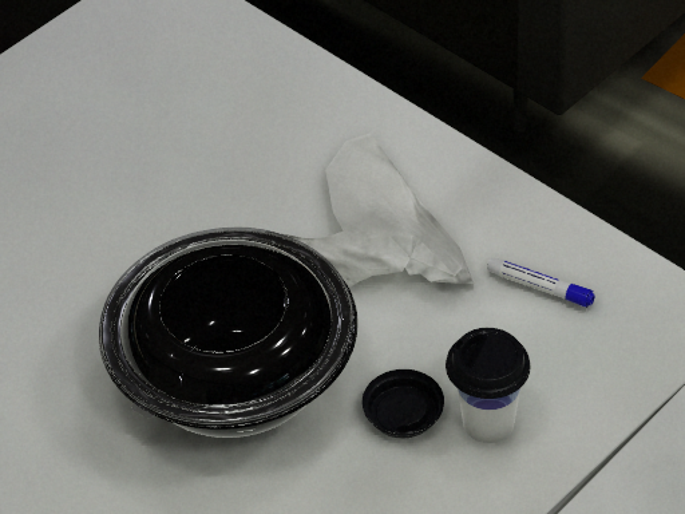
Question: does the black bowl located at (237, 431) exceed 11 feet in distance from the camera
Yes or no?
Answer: No

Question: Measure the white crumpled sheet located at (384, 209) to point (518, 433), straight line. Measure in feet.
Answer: Roughly 1.0 feet.

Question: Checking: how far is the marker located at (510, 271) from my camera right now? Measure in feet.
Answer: I'd say 7.5 feet.

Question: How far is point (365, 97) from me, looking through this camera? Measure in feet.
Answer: Roughly 8.2 feet from the viewpoint.

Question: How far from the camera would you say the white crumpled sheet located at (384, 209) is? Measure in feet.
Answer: Somewhere near 7.6 feet.

